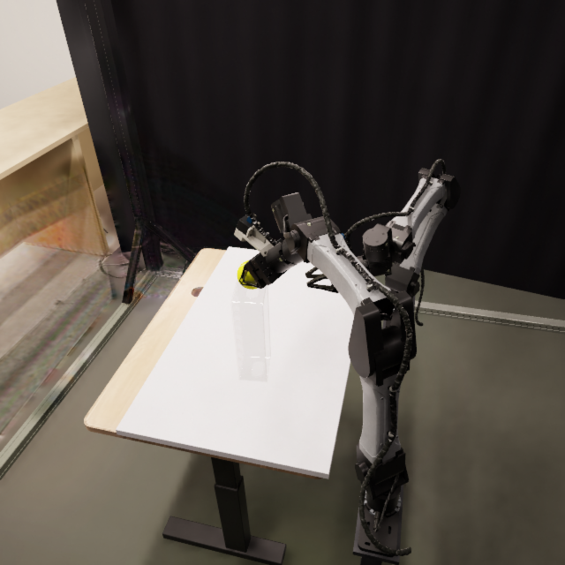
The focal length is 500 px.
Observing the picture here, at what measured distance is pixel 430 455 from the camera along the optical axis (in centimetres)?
185.4

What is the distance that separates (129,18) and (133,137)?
1.847ft

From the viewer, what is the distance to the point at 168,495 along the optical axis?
1.750 meters

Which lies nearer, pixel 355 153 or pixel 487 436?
pixel 487 436

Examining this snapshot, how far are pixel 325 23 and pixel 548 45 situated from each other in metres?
0.904

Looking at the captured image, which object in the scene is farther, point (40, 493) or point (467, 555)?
point (40, 493)

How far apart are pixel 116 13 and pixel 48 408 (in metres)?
1.816

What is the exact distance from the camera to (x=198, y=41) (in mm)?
2303

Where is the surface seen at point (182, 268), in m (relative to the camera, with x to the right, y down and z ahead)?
(-0.574, -0.078, 2.862)

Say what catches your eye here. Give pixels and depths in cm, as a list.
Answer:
- clear plastic long tray (252, 315): 113.1 cm

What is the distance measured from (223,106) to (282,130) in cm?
31.2

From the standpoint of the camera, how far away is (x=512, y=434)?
1.916m

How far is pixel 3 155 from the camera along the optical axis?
7.608 ft

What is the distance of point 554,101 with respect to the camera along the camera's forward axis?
2.059 meters

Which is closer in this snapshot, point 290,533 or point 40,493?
point 290,533

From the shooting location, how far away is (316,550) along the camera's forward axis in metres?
1.589

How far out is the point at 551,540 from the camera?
1.595 meters

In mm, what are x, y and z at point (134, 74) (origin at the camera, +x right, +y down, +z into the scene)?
(-749, -1053, 2529)
